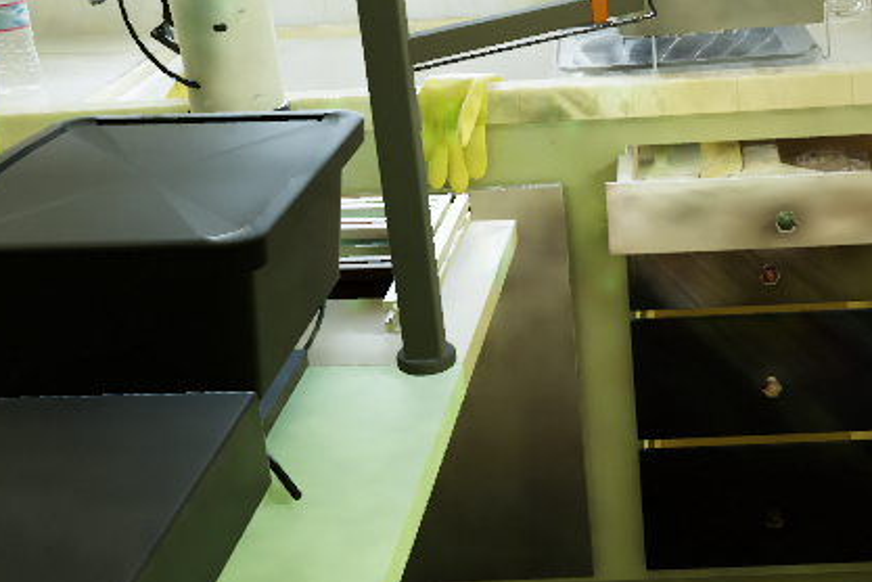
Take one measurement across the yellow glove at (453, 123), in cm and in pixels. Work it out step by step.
Actual size ≈ 16.2 cm
Opposite edges: (441, 186), (463, 73)
Size in pixels = √((463 - 441)² + (186 - 73)²) = 115 px
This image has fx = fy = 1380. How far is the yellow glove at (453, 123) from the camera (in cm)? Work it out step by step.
Distance = focal length · actual size / size in pixels = 1380 · 16.2 / 115 = 194.4 cm
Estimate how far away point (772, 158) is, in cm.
197.7
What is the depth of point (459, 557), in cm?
224.2
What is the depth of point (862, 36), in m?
2.16
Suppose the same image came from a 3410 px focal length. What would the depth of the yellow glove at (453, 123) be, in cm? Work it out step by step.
Distance = focal length · actual size / size in pixels = 3410 · 16.2 / 115 = 480.4 cm
